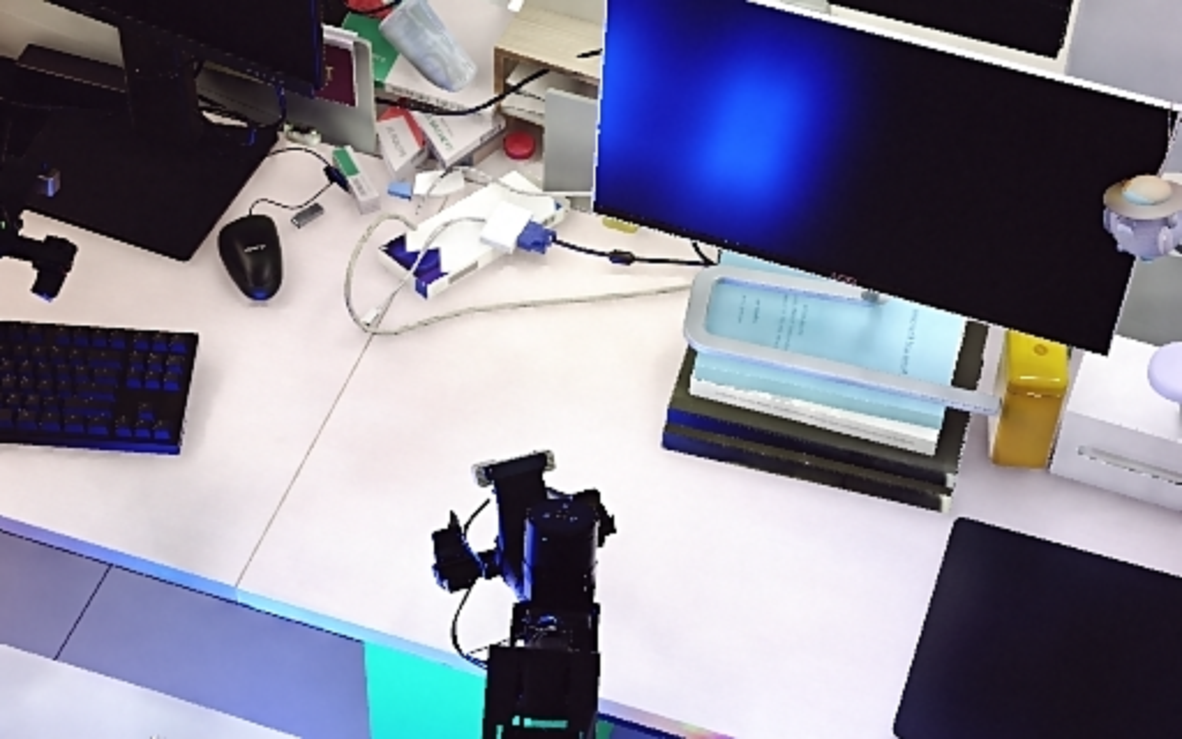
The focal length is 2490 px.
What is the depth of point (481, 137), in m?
2.72
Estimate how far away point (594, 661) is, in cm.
185.8
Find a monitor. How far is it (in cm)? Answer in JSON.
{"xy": [786, 167], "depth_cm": 232.0}
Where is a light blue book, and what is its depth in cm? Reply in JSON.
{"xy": [846, 329], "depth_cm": 247.5}
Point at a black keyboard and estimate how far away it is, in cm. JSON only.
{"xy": [137, 386], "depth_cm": 248.5}
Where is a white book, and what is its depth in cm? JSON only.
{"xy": [857, 428], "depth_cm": 243.3}
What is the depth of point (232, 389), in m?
2.52
